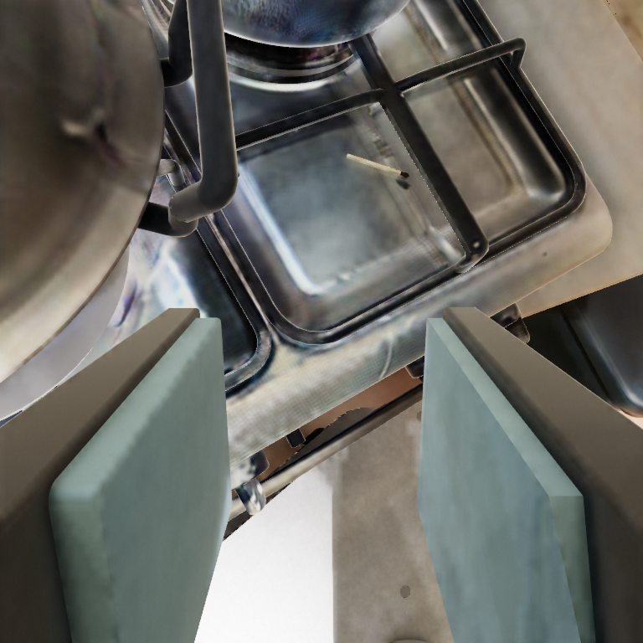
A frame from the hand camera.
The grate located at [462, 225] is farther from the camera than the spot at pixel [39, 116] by 0.164 m.
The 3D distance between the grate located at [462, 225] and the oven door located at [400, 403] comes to 0.201 m.
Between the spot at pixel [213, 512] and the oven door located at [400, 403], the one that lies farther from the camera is the oven door located at [400, 403].
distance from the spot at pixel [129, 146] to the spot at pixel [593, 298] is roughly 0.714 m
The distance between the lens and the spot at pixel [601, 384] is 0.741 m.
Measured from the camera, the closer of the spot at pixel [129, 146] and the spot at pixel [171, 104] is the spot at pixel [129, 146].
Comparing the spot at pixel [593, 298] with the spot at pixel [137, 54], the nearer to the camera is the spot at pixel [137, 54].
